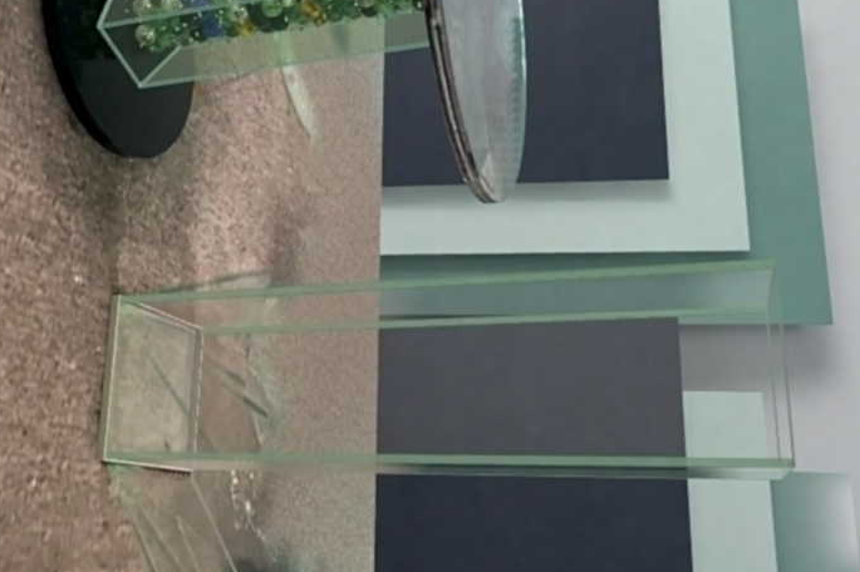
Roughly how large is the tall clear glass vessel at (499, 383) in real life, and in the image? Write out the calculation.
Physical size: about 41.9 cm
Opposite edges: (100, 406), (786, 368)
Size in pixels = sqrt((786 - 100)^2 + (406 - 368)^2) = 687 px
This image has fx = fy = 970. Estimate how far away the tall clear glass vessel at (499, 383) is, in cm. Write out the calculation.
Depth = focal length * physical size / size in pixels = 970 * 41.9 / 687 = 59.2 cm
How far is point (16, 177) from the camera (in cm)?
59.1
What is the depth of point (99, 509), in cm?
64.8
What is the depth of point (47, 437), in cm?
60.2
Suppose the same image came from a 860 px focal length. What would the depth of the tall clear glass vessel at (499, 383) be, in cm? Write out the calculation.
Depth = focal length * physical size / size in pixels = 860 * 41.9 / 687 = 52.5 cm
